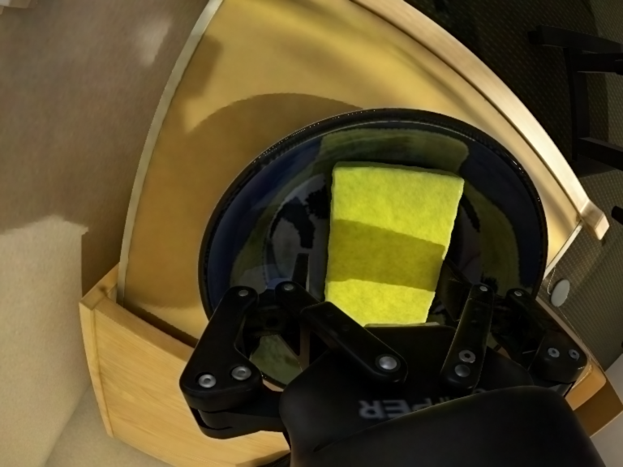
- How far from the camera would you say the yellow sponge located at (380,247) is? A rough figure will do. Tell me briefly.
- 6 in from the camera.
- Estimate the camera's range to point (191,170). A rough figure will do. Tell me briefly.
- Depth: 7 in.
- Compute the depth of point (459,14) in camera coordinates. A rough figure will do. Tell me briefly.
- The camera is 23 in from point (459,14).
